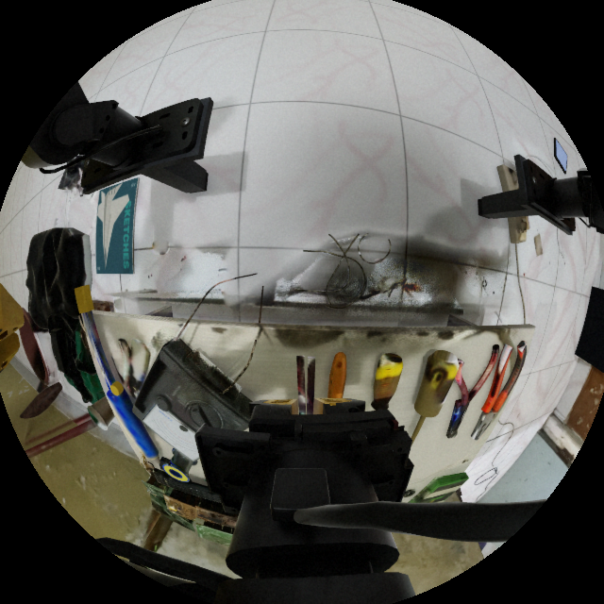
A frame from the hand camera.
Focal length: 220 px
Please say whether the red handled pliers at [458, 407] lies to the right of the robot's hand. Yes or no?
yes
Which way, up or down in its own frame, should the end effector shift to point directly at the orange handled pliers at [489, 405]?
down
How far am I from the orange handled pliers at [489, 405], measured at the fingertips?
0.314 metres
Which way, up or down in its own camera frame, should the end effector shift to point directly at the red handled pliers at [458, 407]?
down
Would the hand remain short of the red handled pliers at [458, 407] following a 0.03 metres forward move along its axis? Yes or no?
yes
